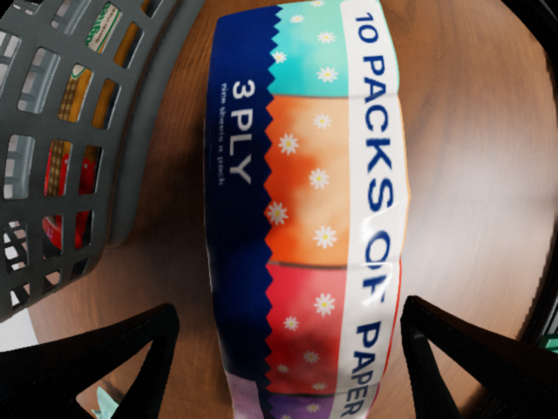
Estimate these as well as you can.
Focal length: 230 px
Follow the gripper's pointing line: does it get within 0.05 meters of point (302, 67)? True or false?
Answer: false
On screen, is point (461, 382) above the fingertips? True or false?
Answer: False.
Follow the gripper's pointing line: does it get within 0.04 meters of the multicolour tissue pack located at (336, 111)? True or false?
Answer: false
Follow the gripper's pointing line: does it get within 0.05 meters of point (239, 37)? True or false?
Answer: false
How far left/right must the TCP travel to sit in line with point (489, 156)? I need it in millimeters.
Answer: For point (489, 156): 128 millimeters right.
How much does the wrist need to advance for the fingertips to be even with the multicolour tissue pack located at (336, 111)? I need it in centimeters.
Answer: The multicolour tissue pack located at (336, 111) is 0.6 centimeters ahead.
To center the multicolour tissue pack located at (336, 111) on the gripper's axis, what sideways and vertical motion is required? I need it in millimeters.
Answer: The alignment correction needed for the multicolour tissue pack located at (336, 111) in the tool frame is 15 millimeters right and 78 millimeters up.
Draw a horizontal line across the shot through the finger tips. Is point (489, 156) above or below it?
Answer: In the shot, point (489, 156) is above the finger tips.
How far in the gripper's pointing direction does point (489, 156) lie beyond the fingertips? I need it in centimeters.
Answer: I'd say 4.0 centimeters.
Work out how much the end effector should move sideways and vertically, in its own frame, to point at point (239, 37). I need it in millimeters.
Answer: The in-plane displacement from the gripper axis to point (239, 37) amounts to 20 millimeters left and 112 millimeters up.
